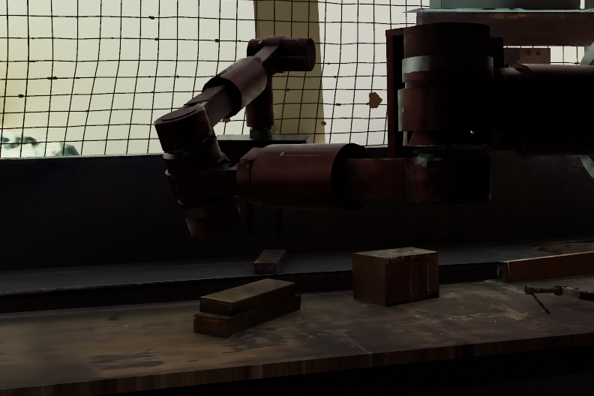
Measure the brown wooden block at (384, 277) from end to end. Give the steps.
Physical size ≈ 13.2 cm
Endpoints: (352, 279), (438, 275)
Size in the image = √((438 - 352)² + (279 - 275)²) = 86 px
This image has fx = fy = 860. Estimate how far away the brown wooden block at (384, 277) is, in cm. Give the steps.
Distance from the camera = focal length · physical size / size in the image = 860 · 13.2 / 86 = 132.0 cm
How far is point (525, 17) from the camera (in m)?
1.790
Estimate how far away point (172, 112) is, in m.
1.071
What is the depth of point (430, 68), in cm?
80.4
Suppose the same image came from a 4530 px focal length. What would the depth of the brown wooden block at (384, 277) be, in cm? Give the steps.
Distance from the camera = focal length · physical size / size in the image = 4530 · 13.2 / 86 = 695.3 cm
